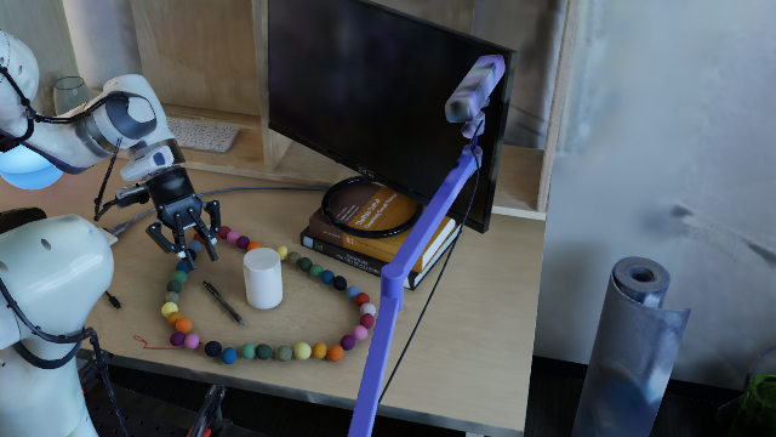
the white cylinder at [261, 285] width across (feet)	0.2
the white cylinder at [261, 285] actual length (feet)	0.4
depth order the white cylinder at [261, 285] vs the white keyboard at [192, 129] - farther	white keyboard
